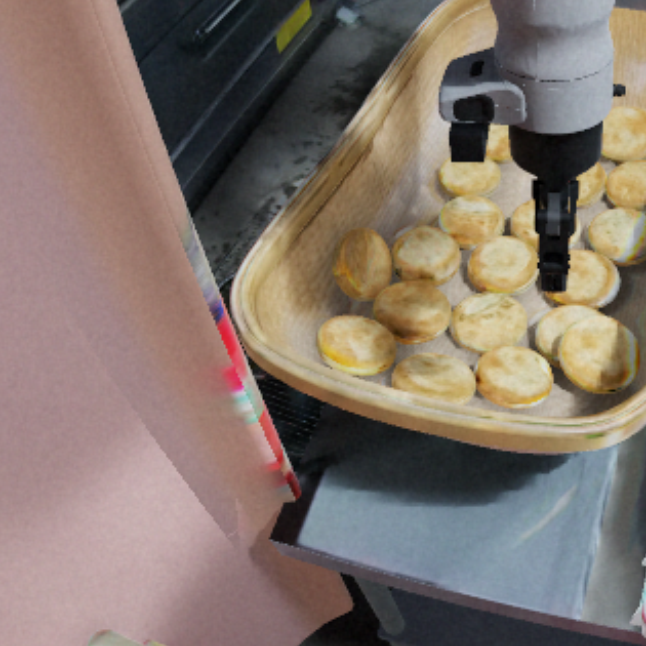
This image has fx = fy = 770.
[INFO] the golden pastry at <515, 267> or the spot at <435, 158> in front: golden pastry at <515, 267>
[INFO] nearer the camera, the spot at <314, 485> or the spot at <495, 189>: spot at <314, 485>
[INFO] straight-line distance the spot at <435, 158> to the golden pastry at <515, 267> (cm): 26.7
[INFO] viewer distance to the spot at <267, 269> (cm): 84.0
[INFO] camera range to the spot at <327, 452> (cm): 90.1
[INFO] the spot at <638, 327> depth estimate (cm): 89.0
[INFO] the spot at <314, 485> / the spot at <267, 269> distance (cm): 25.4
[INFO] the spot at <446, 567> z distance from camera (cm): 78.8
